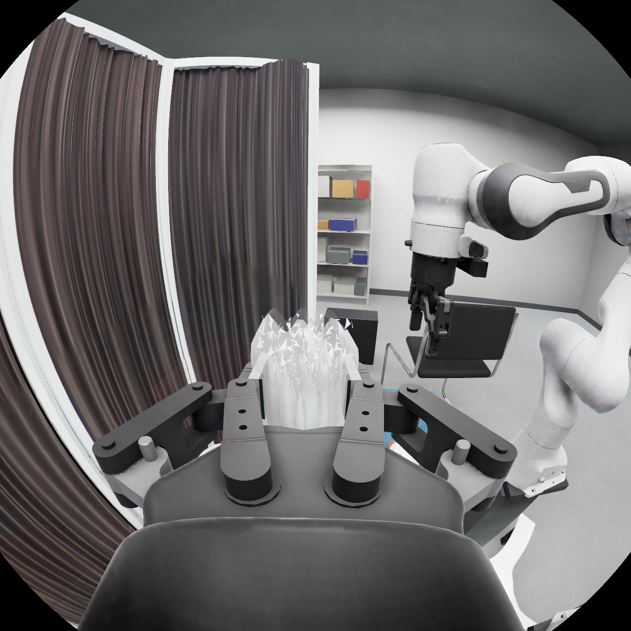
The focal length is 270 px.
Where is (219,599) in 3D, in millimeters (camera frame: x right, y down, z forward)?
(-9, 26, 14)

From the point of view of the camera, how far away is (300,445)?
7.5 centimetres

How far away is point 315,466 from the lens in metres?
0.07

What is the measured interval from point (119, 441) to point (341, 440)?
2.70 inches

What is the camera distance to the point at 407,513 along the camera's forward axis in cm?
4.8

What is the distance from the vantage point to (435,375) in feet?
4.34

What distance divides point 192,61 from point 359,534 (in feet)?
3.10

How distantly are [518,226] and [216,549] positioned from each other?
36.6cm

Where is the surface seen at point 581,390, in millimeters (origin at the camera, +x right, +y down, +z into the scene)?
(471, 133, 303)

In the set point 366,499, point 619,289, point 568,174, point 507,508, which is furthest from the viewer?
point 507,508

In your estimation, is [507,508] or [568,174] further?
[507,508]

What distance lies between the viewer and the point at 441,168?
31.4 cm

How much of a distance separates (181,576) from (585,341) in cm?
60.0

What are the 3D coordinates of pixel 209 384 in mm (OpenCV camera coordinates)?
(-45, 30, 108)

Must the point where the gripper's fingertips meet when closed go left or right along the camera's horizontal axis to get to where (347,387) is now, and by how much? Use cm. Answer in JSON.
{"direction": "right", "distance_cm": 2.0}

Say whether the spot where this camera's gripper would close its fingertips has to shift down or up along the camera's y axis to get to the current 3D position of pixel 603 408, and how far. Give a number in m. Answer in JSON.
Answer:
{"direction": "down", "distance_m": 0.126}

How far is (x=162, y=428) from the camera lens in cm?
7.7

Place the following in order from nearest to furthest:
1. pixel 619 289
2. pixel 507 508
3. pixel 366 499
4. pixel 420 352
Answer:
pixel 366 499 < pixel 619 289 < pixel 507 508 < pixel 420 352

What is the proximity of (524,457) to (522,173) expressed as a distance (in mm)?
580

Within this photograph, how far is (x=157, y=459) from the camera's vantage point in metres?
0.07

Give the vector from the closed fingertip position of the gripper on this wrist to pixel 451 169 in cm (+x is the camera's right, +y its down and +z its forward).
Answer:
(19.6, -23.8, 15.8)

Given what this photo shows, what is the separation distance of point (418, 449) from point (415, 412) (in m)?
0.02

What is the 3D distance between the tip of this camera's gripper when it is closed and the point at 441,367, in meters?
1.42

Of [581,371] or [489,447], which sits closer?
[489,447]

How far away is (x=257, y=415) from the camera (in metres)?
0.08

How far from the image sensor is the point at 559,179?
0.22 metres
